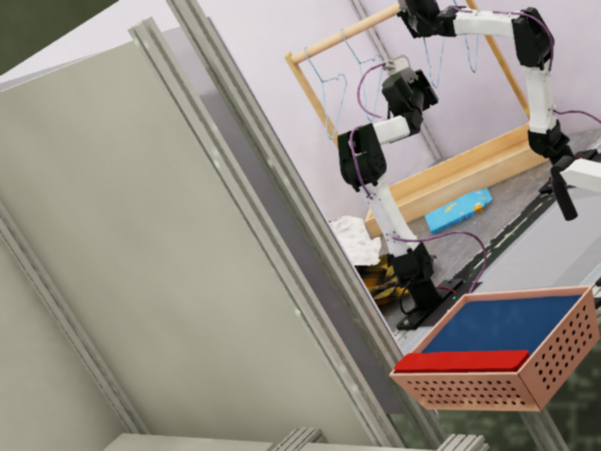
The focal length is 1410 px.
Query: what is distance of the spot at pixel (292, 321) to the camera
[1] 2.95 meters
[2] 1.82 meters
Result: 1
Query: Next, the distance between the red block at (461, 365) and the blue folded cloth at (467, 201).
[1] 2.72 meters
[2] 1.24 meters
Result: 2
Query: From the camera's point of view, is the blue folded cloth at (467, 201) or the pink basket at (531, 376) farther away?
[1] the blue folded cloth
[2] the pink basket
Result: 1
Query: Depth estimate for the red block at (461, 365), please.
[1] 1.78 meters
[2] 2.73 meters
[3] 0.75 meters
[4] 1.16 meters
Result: 2
